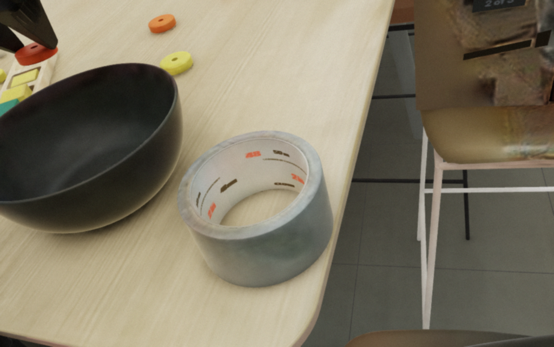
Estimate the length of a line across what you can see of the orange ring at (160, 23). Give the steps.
True span ≈ 3.7 cm
Edge pixels: (149, 28), (175, 18)
Span in pixels = √((175 - 149)² + (28 - 18)²) = 28 px
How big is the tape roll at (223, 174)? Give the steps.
True span ≈ 10.4 cm
Edge pixels: (226, 139), (295, 277)
Span in pixels = √((295 - 226)² + (277 - 139)²) = 154 px
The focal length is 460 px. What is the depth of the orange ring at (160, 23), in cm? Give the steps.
Depth = focal length × true span / span in pixels = 460 × 3.7 / 28 = 60.8 cm
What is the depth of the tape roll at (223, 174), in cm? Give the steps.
Depth = focal length × true span / span in pixels = 460 × 10.4 / 154 = 31.1 cm
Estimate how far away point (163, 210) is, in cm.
35.8
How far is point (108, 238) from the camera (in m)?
0.350
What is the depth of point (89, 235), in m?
0.358
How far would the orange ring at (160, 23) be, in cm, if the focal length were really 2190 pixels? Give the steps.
Depth = focal length × true span / span in pixels = 2190 × 3.7 / 28 = 289.4 cm
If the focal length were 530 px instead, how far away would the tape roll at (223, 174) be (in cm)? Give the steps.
Depth = focal length × true span / span in pixels = 530 × 10.4 / 154 = 35.8 cm
